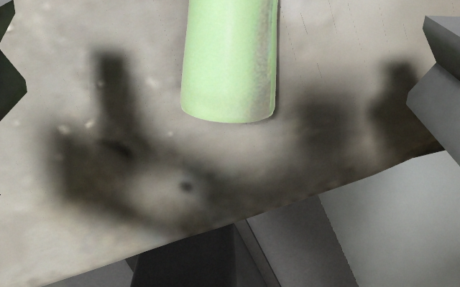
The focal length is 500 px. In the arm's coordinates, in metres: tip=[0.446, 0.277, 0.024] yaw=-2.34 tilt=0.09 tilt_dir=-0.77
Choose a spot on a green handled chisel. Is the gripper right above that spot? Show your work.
Green handled chisel: at (247, 34)
Spot straight below the gripper: (219, 17)
Gap right in the picture ≈ 0.008 m
Gap up in the picture ≈ -0.005 m
Picture right, in the arm's axes = (cos(yaw), sin(yaw)) = (cos(-2.34), sin(-2.34)) = (-0.696, -0.718)
Picture up, in the arm's axes = (-sin(yaw), cos(yaw)) = (0.718, -0.696)
Move = gap right × picture right + gap up × picture up = 0.008 × (-0.696, -0.718) + (-0.005) × (0.718, -0.696) = (-0.009, -0.002) m
Goal = tip + move = (0.446, 0.277) + (-0.009, -0.002) = (0.437, 0.275) m
Distance to move = √((-0.009)² + (-0.002)²) = 0.009 m
Lined up (within 0.02 m)? 0.009 < 0.02, so yes
